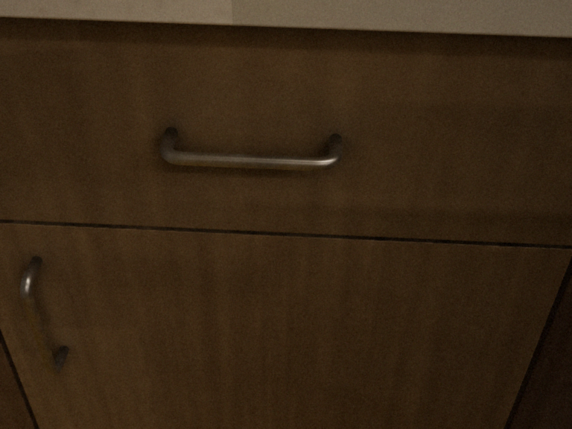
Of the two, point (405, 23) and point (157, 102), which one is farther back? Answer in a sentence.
Between point (405, 23) and point (157, 102), the object deeper in the scene is point (157, 102).
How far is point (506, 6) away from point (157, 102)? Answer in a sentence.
Measured point to point, point (506, 6) and point (157, 102) are 20.0 cm apart.
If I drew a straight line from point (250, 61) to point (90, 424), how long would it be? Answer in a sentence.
From point (250, 61) to point (90, 424) it is 40.7 cm.
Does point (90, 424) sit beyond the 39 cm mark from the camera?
Yes.
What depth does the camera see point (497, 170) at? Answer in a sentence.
Point (497, 170) appears at a camera distance of 41.2 cm.
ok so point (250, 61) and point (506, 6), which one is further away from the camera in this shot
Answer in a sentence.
Measured from the camera, the farther of point (250, 61) and point (506, 6) is point (250, 61).
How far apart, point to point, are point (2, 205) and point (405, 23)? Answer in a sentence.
Measured in 3D, the distance from point (2, 205) to point (405, 23) is 29.6 cm.
